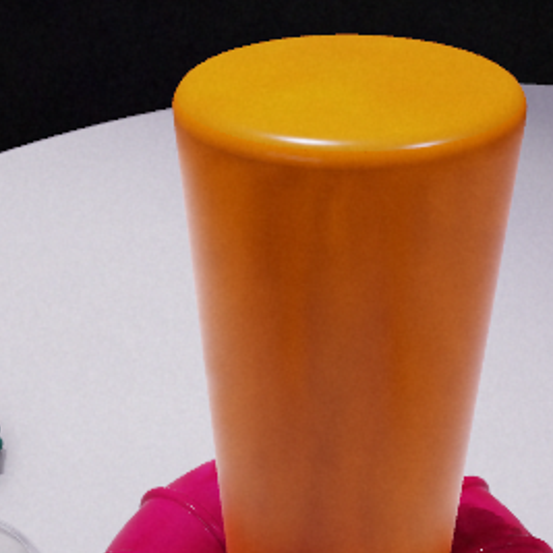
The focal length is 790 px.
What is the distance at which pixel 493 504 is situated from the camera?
154 millimetres

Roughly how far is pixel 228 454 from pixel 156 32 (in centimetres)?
136.8

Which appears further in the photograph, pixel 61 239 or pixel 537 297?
pixel 61 239

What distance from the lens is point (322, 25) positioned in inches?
49.46

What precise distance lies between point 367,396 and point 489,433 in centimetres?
24.5

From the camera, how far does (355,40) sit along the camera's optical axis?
10.4cm

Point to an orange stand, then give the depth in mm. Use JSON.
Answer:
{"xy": [319, 305], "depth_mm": 85}

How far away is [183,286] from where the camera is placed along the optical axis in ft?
1.39

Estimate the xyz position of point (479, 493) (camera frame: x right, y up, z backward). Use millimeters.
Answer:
(41, -44, -156)

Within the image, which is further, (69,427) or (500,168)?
(69,427)

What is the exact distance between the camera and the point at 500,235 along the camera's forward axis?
9.0cm

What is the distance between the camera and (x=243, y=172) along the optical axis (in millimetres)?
80

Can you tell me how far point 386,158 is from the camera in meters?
0.08

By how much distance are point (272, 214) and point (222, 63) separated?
26 mm

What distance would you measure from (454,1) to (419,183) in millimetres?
1166

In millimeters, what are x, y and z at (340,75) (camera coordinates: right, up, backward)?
(7, 22, -90)

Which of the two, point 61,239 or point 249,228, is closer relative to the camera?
point 249,228

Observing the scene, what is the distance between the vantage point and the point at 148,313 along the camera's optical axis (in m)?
0.40
